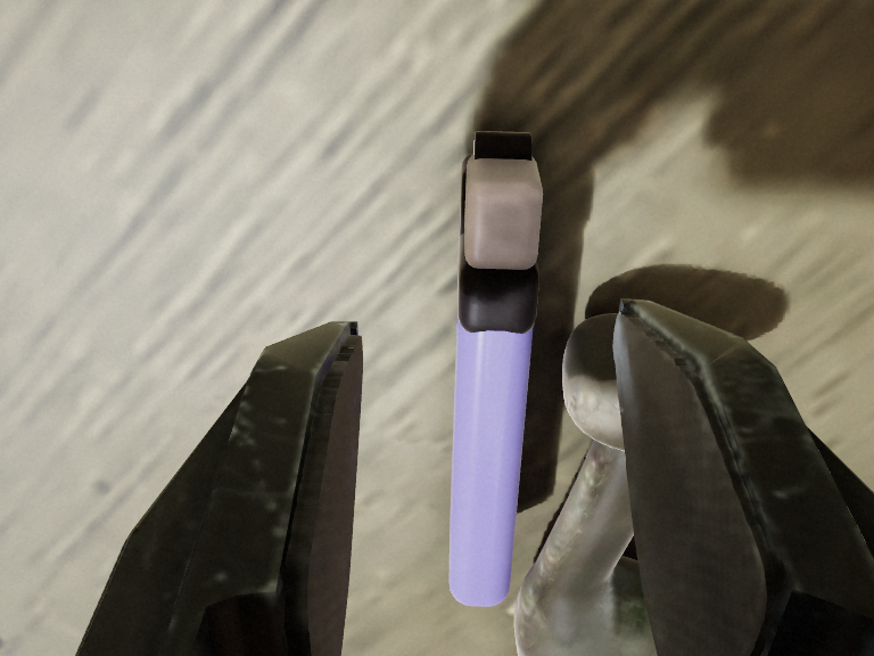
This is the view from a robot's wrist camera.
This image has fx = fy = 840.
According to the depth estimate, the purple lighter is 5 inches from the camera.
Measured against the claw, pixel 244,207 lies left.
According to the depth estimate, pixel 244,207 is 5 inches from the camera.
